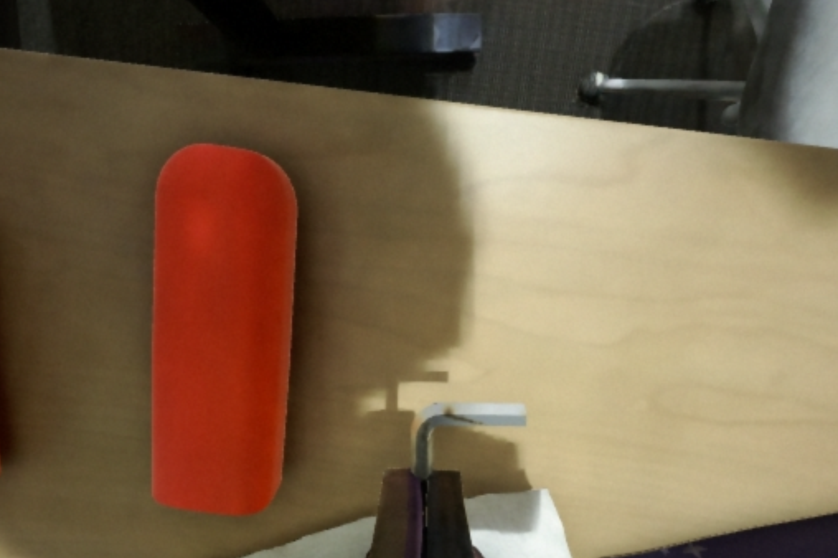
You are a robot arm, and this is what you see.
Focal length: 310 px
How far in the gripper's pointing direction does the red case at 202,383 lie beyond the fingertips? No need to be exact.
3 cm.
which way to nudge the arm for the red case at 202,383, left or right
Left.
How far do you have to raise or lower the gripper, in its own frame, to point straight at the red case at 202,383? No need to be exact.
2 cm up.
